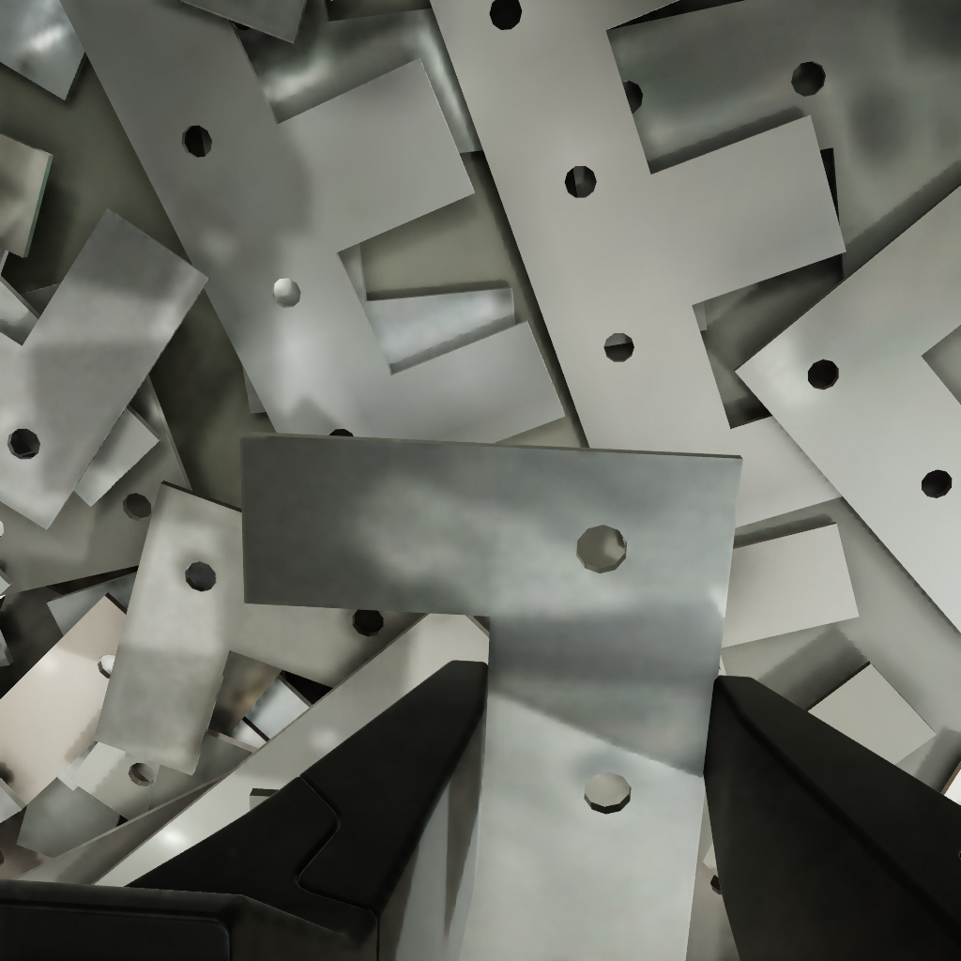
* **lateral correction for the hinge leaf at (381, 130):** left
* **fingertip approach offset of the hinge leaf at (381, 130):** 7.3 cm
* **hand lateral shift for the grey hinge leaf at (83, 350):** 7.5 cm left
* **gripper advance needed to reach the grey hinge leaf at (83, 350):** 5.7 cm
